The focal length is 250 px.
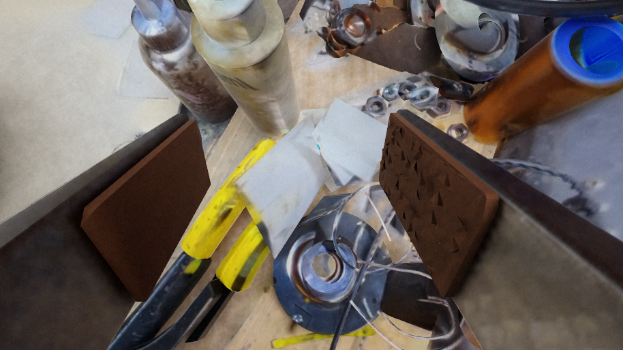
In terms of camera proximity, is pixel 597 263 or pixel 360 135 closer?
pixel 597 263

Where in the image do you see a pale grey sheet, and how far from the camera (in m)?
[345,152], 0.200 m

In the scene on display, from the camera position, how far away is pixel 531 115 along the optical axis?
0.567 ft

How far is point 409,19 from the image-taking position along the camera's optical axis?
230 millimetres

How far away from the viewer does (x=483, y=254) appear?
4.4cm

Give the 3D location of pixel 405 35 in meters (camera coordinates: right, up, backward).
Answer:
(0.079, 0.118, -0.220)

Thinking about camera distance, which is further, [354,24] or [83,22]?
[83,22]

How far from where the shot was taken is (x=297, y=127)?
0.665 ft

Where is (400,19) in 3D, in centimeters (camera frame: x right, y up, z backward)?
(7.9, 14.0, -23.5)

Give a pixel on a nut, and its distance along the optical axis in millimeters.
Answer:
[442,105], 224 millimeters

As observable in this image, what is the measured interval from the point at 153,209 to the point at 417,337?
0.577ft

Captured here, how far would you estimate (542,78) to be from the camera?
15.2cm

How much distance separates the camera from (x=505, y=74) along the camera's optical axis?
0.181 meters

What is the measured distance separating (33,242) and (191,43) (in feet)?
0.531

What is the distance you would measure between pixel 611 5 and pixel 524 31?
0.112m

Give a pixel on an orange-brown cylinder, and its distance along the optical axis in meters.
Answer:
(508, 96), 0.177 meters

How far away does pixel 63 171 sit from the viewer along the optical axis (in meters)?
0.224

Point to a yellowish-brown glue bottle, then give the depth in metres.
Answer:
(253, 86), 0.133 metres

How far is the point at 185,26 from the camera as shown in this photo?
152 millimetres

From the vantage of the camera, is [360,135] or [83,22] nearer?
[360,135]

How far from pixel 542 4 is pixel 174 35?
20.4 centimetres
